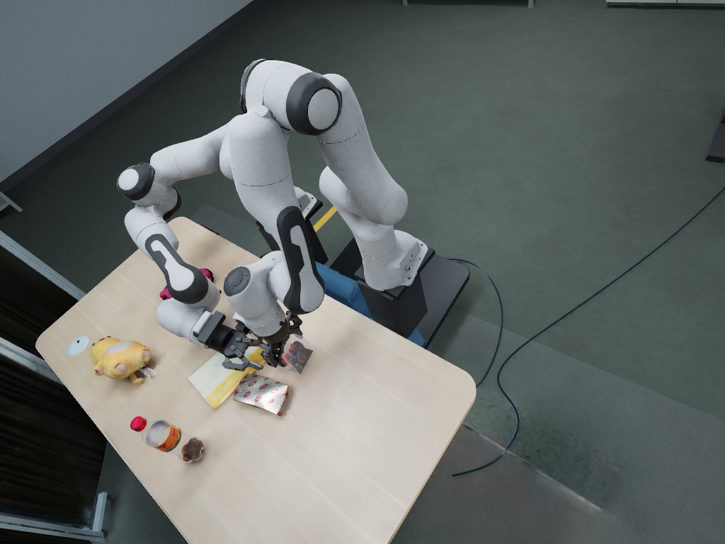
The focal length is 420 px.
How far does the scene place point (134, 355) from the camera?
1.250 m

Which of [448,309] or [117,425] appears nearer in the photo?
[117,425]

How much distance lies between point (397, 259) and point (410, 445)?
0.492m

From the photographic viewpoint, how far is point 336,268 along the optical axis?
2.014 m

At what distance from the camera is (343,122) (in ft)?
2.712

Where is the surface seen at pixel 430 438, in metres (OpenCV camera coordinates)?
(0.160, 0.393, 0.984)

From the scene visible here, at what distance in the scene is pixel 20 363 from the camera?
1.483 metres

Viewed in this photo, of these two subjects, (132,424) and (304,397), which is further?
(304,397)

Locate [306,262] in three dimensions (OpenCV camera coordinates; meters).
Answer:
(-0.116, -0.020, 0.858)

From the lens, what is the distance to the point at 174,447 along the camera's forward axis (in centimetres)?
99.4

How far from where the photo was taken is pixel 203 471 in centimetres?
106.4

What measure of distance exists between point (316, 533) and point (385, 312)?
650 millimetres

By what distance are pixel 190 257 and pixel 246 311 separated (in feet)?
2.570

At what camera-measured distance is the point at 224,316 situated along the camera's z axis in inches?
44.69

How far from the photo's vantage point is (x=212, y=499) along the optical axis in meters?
1.018

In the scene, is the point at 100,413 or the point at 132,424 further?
the point at 100,413

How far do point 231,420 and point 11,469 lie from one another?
813 millimetres
